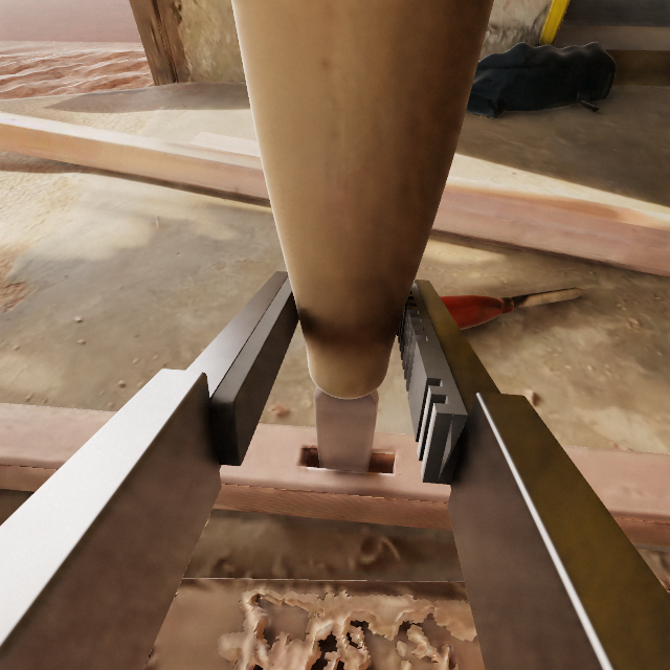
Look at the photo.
Could you check if point (339, 395) is closer to the camera than 6 inches?
Answer: Yes
Please verify whether the lens is less than 0.88 inches from the chisel located at (349, 83).
Answer: No
What depth would a depth sensor at the camera report for the light wooden board located at (87, 149)? In inches, please. Roughly is fine.
Answer: 19
